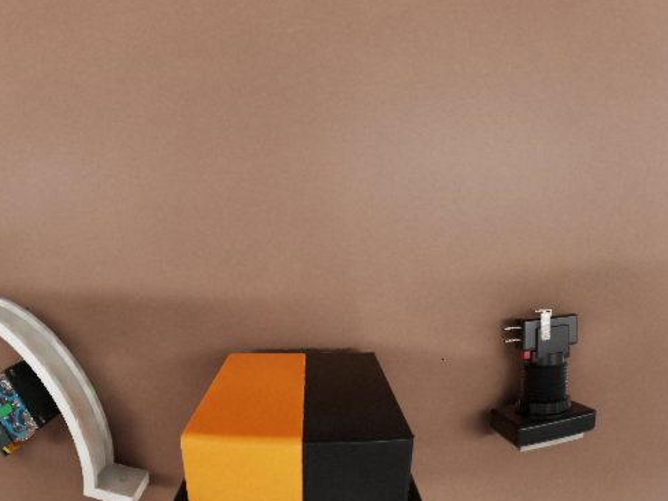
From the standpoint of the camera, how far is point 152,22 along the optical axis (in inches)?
7.07

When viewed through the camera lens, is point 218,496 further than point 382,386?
No

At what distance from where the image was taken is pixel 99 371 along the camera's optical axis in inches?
7.55

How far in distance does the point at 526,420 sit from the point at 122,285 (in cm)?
20.3

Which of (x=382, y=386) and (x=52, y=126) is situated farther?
(x=52, y=126)

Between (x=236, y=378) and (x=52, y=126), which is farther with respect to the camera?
(x=52, y=126)

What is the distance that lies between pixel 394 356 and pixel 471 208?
0.259 feet

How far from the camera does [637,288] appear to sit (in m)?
0.208

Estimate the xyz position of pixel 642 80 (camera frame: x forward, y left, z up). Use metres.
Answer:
(0.199, -0.189, 0.099)

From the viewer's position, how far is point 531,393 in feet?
0.612

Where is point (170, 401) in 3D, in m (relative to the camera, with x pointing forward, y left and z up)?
(0.195, 0.081, -0.077)

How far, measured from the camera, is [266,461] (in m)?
0.105

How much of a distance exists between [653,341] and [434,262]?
16.1 centimetres

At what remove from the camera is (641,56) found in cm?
19.8

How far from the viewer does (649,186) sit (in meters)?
0.204

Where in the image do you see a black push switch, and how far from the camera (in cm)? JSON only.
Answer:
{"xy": [537, 405], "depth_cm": 18.2}

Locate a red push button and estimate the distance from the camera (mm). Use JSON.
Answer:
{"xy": [19, 416], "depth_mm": 160}

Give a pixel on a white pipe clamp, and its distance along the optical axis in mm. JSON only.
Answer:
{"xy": [3, 316], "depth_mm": 172}

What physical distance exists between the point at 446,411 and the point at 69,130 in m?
0.239

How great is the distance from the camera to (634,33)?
0.197 metres
